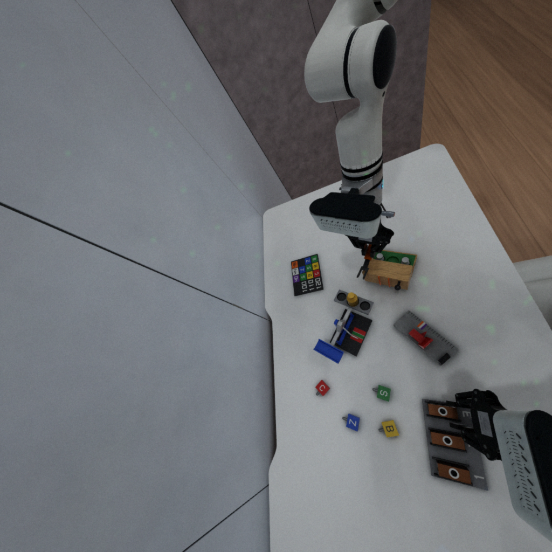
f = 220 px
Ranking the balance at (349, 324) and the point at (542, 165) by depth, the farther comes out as the point at (542, 165).
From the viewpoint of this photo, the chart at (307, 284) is 67 centimetres away.
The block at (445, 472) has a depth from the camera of 39 centimetres.
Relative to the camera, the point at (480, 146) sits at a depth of 133 centimetres.
